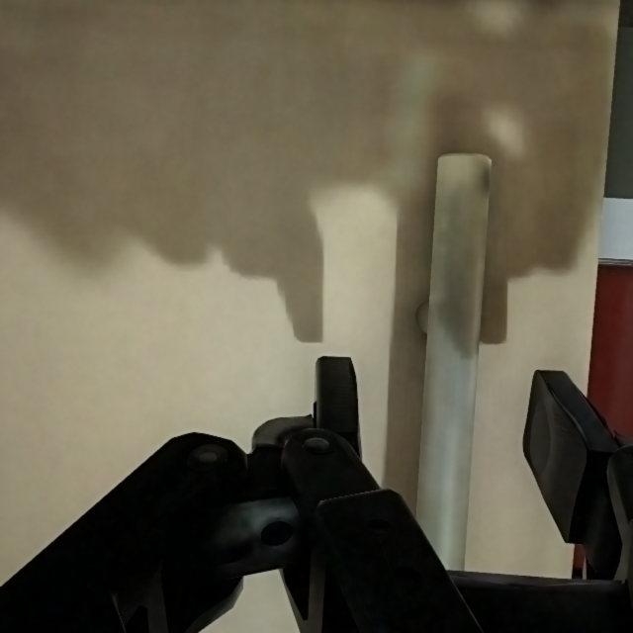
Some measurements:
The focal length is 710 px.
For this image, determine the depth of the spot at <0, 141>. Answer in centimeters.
around 18.6 centimeters
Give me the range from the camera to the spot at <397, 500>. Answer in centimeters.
around 9.7 centimeters
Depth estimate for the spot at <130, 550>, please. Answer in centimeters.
around 9.1 centimeters
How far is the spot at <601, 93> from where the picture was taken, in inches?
around 7.5 inches
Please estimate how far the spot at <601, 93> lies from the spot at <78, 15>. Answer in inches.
around 5.5 inches
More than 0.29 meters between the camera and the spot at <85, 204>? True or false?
false
